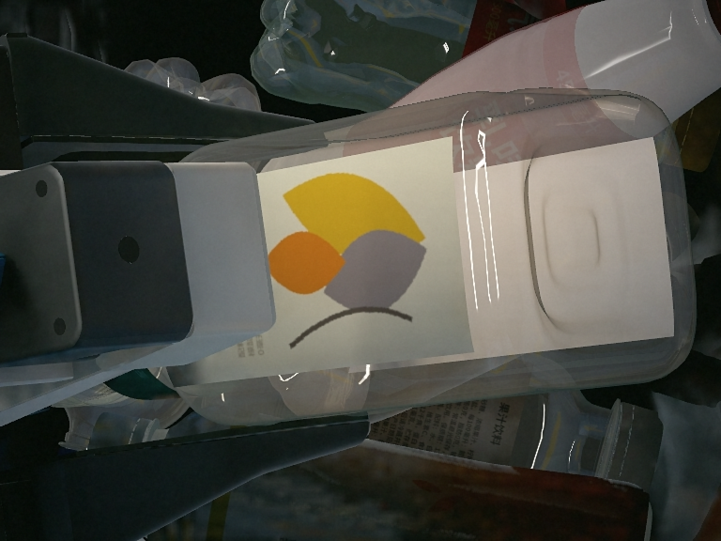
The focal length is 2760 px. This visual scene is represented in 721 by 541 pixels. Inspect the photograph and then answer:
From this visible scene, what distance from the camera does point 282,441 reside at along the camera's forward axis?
1.797ft

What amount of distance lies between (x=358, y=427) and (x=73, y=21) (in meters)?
0.31

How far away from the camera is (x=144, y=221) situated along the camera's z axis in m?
0.44

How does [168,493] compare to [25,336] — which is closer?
[25,336]

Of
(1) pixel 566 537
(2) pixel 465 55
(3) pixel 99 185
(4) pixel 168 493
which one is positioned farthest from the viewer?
(2) pixel 465 55

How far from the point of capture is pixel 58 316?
43.3 centimetres

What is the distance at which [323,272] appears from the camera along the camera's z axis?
0.51 m

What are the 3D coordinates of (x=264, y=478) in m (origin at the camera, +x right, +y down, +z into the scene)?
(-0.031, 0.066, 0.880)

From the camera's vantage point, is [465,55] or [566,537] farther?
[465,55]

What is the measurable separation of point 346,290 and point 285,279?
16mm

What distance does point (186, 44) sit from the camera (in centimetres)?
99.3

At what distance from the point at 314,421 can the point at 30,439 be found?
0.42m

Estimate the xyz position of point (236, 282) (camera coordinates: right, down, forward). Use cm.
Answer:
(-2.1, 0.2, 45.7)

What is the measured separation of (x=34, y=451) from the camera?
969 millimetres

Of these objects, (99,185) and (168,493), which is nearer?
(99,185)

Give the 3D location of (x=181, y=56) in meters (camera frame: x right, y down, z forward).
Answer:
(-0.064, -0.077, 0.992)

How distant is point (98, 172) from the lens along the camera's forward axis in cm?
43.8

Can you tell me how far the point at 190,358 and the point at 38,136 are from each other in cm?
7.0

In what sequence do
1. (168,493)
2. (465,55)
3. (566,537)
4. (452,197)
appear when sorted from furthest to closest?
(465,55), (566,537), (168,493), (452,197)

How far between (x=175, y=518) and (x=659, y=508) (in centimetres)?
43.1

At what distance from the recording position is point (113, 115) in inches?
20.89

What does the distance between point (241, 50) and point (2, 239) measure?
0.56 meters

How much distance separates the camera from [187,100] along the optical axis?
0.55 metres
